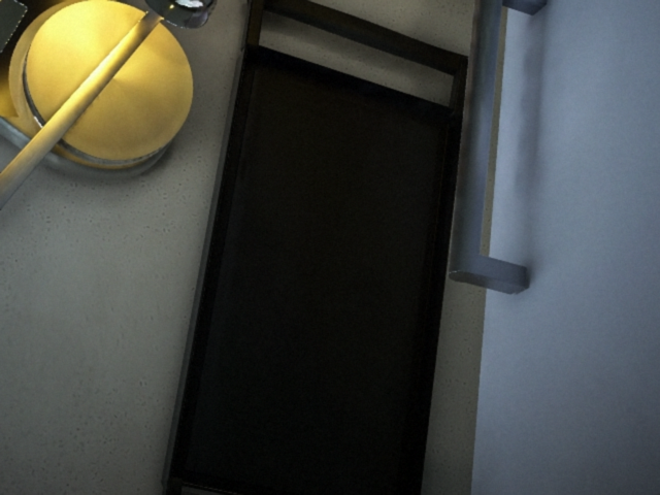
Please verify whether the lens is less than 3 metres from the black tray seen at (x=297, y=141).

yes

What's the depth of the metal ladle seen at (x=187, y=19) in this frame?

It's roughly 1.31 metres from the lens.

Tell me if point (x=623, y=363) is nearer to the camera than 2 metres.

yes

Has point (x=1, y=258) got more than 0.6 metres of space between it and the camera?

yes

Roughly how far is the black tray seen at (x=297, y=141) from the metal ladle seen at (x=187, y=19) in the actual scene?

Around 0.14 metres, point to point.

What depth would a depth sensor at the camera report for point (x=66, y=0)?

Its depth is about 1.30 metres.

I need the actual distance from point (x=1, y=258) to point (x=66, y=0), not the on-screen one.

Looks like 0.23 metres.

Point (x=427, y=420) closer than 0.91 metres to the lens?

no

